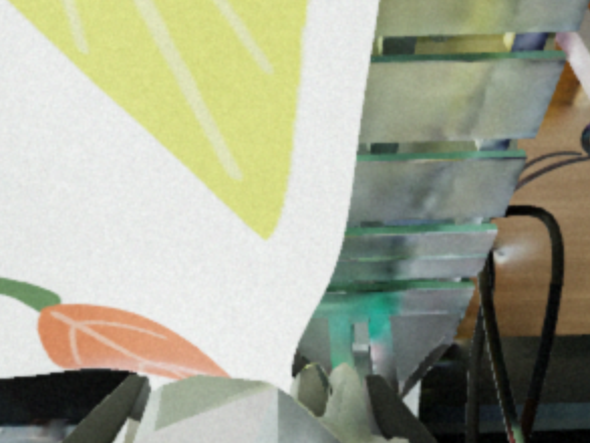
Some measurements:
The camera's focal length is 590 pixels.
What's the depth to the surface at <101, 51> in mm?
152 millimeters
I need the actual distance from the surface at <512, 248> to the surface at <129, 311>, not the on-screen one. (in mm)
1347 millimeters
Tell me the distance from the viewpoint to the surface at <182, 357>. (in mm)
269 millimeters
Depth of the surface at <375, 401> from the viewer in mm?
120 millimeters
